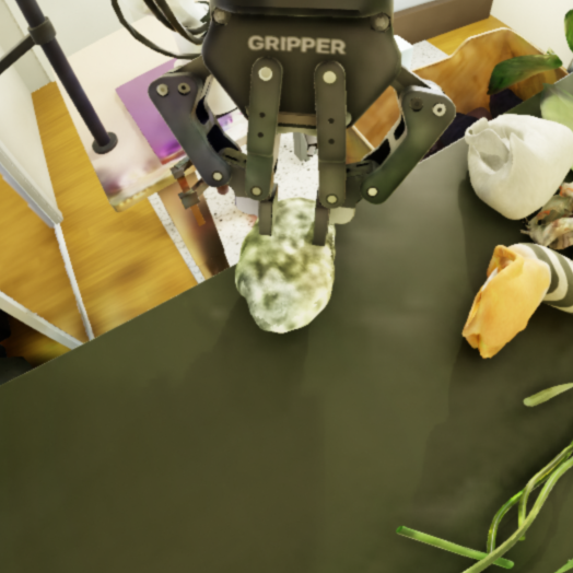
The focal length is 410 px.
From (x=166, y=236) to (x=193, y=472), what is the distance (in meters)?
1.867

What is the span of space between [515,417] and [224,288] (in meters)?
0.185

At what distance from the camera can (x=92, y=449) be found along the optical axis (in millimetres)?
199

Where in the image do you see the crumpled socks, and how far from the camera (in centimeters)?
[564, 219], 21.1 centimeters

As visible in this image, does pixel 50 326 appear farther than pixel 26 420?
Yes

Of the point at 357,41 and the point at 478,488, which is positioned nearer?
the point at 357,41

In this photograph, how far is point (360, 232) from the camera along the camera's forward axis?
24.6 cm

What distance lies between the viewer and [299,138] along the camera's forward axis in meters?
1.875

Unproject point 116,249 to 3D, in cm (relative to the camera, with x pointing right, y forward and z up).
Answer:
(-85.9, 192.8, 17.7)

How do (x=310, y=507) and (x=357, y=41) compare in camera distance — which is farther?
(x=310, y=507)

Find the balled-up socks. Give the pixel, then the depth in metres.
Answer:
[507,183], 0.215 metres

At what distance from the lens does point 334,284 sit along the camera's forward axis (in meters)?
0.234

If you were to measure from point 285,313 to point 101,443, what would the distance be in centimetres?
12.9

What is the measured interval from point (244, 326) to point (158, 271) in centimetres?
175.1

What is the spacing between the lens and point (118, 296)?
5.994ft

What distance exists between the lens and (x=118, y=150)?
85.3 cm

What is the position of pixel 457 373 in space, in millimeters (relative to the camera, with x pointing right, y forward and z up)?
(95, 211, -49)

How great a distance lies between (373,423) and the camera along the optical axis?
0.666ft

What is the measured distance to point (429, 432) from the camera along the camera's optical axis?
0.654 feet
